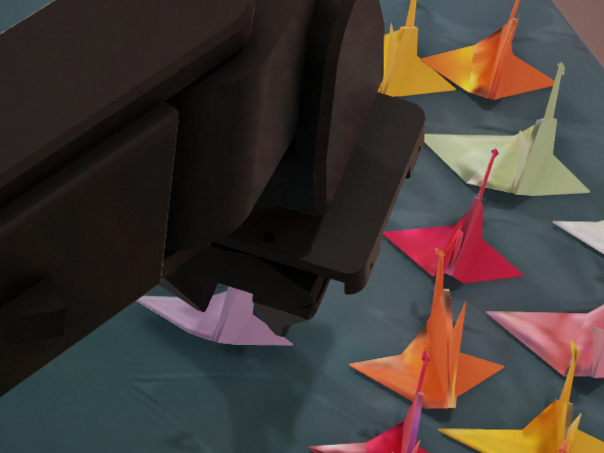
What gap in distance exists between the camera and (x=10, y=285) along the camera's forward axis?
35.68 inches

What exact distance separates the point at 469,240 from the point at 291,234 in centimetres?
14.7

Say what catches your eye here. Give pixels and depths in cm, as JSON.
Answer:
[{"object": "orange crane", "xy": [469, 66], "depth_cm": 127.4}, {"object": "pale green crane", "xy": [470, 154], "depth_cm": 124.7}, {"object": "red crane", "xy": [459, 240], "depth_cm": 118.1}, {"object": "pink crane", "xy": [594, 338], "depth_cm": 115.3}, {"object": "yellow crane", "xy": [553, 422], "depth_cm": 116.9}]

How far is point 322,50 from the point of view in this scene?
1.00 metres

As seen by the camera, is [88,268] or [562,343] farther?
[562,343]

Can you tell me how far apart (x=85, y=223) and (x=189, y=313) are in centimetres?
27.3

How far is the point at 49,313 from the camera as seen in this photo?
0.91m

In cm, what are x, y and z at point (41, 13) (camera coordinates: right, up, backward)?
(-6.9, 5.7, -94.5)

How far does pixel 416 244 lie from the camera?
4.003 feet

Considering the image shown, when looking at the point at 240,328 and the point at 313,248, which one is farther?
the point at 240,328

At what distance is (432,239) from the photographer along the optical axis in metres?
1.22

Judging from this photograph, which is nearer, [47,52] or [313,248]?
[47,52]

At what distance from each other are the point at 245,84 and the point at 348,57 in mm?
72

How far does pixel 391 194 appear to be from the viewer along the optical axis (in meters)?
1.09

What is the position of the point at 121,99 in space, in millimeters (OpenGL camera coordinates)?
(-47, 33, -922)

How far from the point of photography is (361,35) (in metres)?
1.03

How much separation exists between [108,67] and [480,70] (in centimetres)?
35.8

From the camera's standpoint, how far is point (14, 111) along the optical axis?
2.995ft
